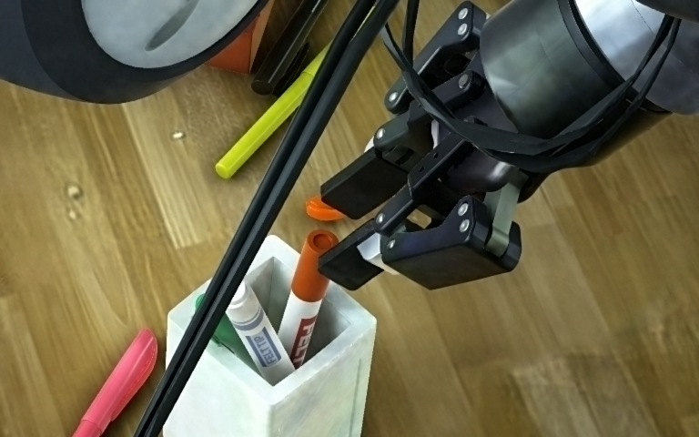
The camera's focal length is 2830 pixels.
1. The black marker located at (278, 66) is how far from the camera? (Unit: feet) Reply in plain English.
Maybe 4.8ft.
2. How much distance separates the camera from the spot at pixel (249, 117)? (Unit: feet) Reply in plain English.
It's roughly 4.7ft from the lens.
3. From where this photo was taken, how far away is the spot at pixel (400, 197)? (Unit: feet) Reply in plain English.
About 3.8ft from the camera.
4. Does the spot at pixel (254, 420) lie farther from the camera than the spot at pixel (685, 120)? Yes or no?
no
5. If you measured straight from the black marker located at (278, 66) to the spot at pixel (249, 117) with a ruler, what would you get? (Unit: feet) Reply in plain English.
Around 0.1ft, point to point.
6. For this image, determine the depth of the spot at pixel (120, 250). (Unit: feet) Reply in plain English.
Close to 4.6ft.
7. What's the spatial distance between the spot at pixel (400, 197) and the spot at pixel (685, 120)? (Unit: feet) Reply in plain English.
They're about 1.1ft apart.
